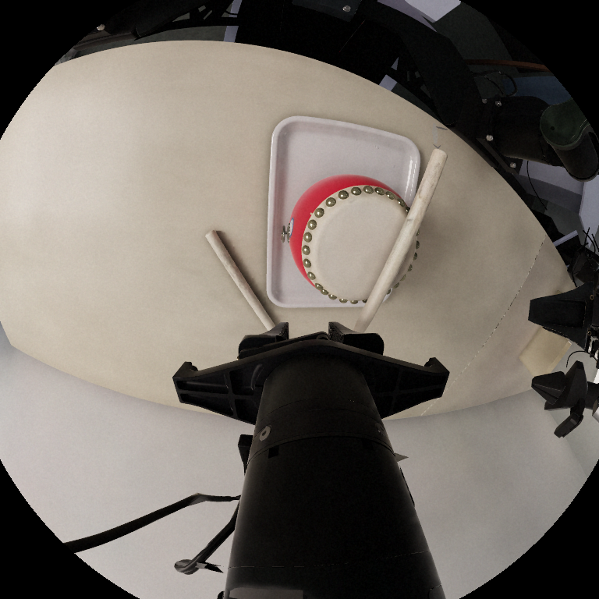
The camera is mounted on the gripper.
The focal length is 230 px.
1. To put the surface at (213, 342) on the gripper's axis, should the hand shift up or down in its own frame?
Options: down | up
down
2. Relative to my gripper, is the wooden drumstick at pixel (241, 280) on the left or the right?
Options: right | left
left
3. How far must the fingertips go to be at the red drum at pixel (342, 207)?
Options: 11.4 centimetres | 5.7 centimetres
11.4 centimetres
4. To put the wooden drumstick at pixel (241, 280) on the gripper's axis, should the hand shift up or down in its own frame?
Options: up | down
up
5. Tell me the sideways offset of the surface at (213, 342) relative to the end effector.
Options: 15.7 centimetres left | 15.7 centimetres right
15.7 centimetres left
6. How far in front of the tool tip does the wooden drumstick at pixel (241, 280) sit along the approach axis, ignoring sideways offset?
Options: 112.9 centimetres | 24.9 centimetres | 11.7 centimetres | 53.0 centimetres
11.7 centimetres
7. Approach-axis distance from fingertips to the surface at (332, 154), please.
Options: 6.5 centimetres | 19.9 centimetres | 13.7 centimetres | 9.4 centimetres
9.4 centimetres
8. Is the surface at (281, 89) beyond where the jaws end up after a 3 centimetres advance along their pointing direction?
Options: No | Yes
Yes
